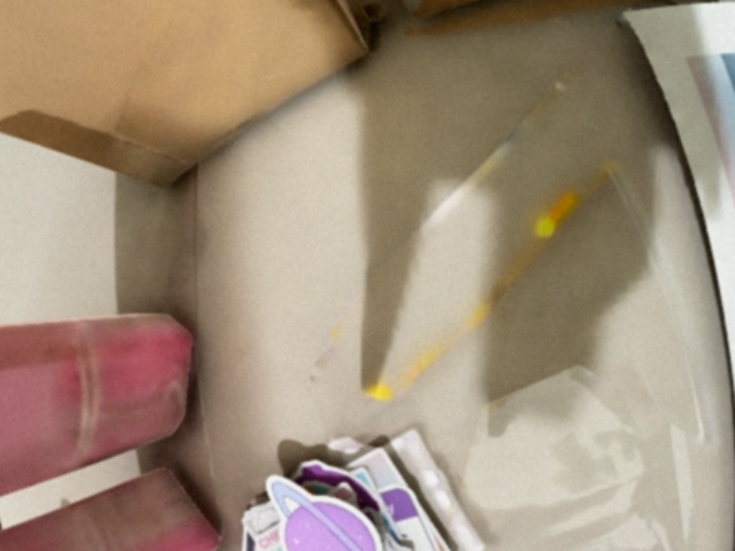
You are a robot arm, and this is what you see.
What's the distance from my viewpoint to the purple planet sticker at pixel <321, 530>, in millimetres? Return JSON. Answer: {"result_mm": 107}
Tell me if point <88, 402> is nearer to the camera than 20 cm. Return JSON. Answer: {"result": true}
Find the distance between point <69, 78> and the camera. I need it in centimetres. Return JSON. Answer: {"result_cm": 8.1}
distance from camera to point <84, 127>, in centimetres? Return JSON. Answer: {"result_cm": 9.8}
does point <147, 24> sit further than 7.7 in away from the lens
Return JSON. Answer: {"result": false}
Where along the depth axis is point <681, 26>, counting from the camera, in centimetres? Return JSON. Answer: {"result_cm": 8.3}
